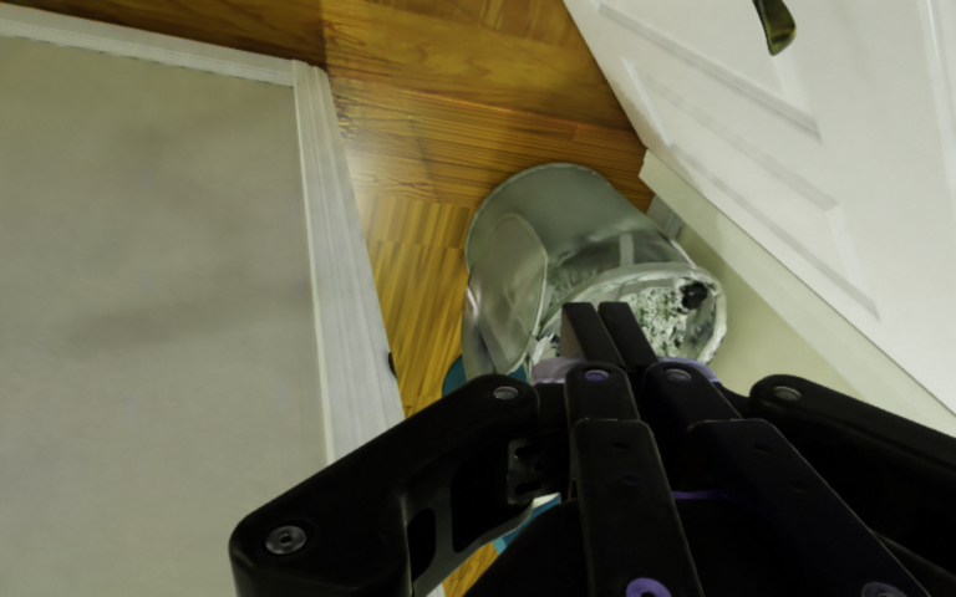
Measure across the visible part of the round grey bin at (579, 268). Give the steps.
Real size ~ 52.8 cm
Endpoints: (468, 281), (689, 257)
Size in pixels = sqrt((689 - 468)**2 + (281 - 257)**2) = 222 px
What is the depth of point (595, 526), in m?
0.080
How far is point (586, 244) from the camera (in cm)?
134.8
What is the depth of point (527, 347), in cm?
127.6
